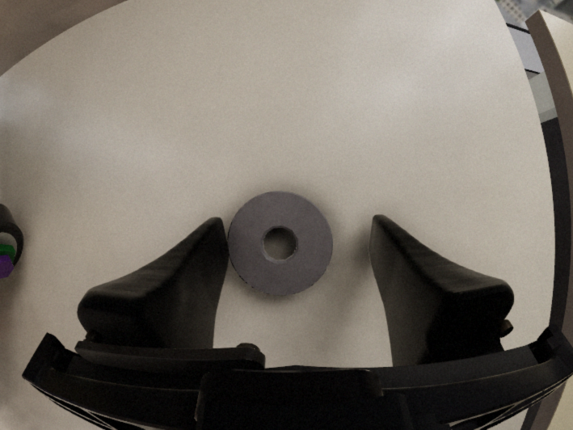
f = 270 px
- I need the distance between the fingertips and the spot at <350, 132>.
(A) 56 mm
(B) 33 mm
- A
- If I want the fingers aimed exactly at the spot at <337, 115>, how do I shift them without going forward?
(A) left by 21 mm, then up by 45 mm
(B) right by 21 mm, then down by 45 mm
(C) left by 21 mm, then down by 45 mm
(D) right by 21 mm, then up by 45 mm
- D
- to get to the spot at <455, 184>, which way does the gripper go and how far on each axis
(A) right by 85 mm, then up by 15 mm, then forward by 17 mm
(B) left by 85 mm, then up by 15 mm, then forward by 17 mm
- A
